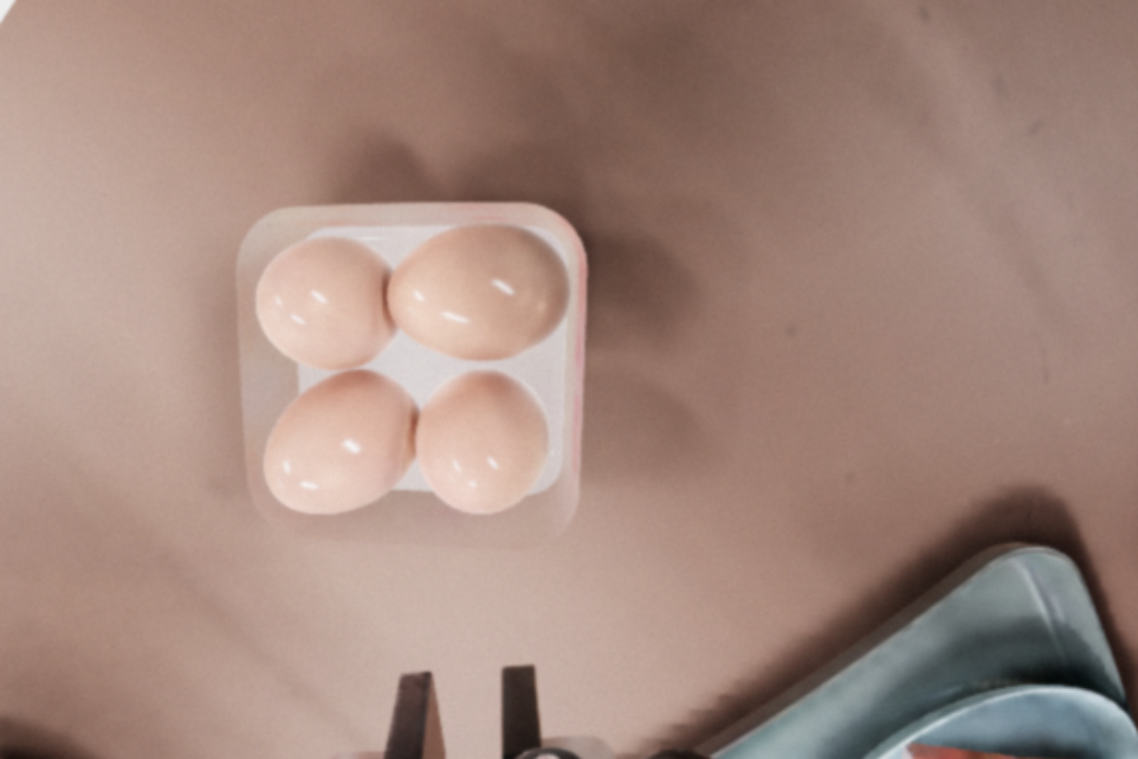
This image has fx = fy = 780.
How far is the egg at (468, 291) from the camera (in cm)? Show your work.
Actual span ≈ 5.0 cm
Edge pixels: (388, 291), (571, 291)
Span in pixels = 571 - 388 = 183 px
Depth = focal length × actual span / span in pixels = 780 × 5.0 / 183 = 21.3 cm
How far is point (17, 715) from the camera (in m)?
0.321
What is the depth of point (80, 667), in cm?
30.6
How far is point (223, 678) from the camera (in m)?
0.298
